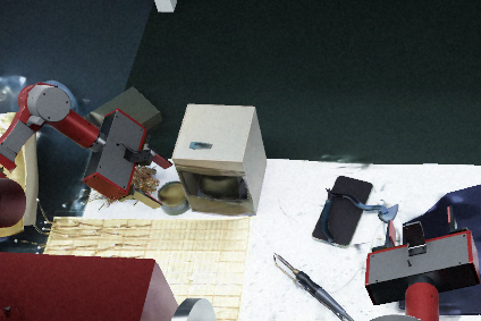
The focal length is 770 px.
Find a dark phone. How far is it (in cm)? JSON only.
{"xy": [338, 214], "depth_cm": 151.9}
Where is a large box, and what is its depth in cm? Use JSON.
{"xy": [237, 132], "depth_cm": 144.8}
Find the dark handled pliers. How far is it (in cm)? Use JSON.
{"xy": [325, 221], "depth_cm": 150.2}
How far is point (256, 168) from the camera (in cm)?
152.9
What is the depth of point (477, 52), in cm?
176.9
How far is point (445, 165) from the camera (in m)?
1.59
